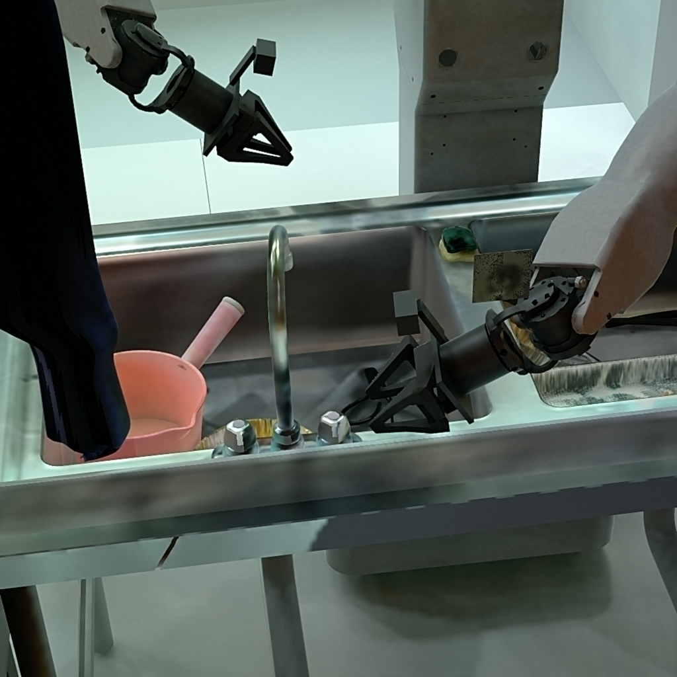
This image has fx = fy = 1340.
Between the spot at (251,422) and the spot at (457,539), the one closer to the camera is the spot at (251,422).
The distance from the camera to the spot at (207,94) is five feet.
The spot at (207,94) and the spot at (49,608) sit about four feet from each other.
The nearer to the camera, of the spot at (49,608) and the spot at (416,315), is the spot at (416,315).
